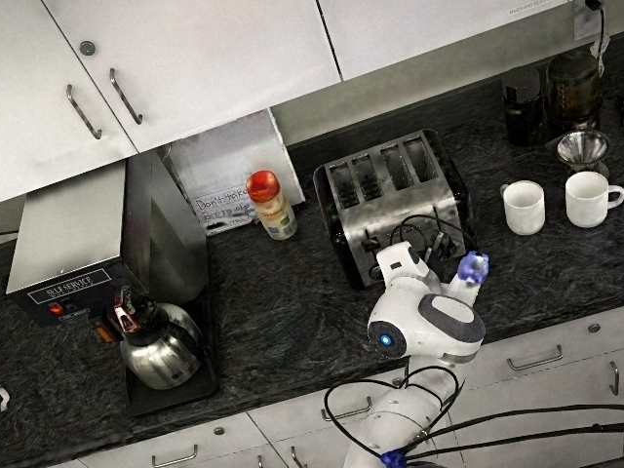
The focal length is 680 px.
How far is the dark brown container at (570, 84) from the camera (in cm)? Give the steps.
True size ~ 16.7 cm
Edges: (567, 51), (576, 129)
Size in pixels = sqrt((576 - 567)**2 + (129 - 51)**2) = 79 px
Distance from the camera = focal length * true size / size in pixels = 680 * 16.7 / 79 = 143.7 cm
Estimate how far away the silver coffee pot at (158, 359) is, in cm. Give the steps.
True size ~ 16.2 cm
Edges: (127, 366), (191, 318)
Size in pixels = sqrt((191 - 127)**2 + (366 - 318)**2) = 80 px
Distance from the camera = focal length * true size / size in pixels = 680 * 16.2 / 80 = 137.7 cm
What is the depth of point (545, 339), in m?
1.364
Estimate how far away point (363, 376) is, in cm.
136.8
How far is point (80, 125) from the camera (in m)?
1.218
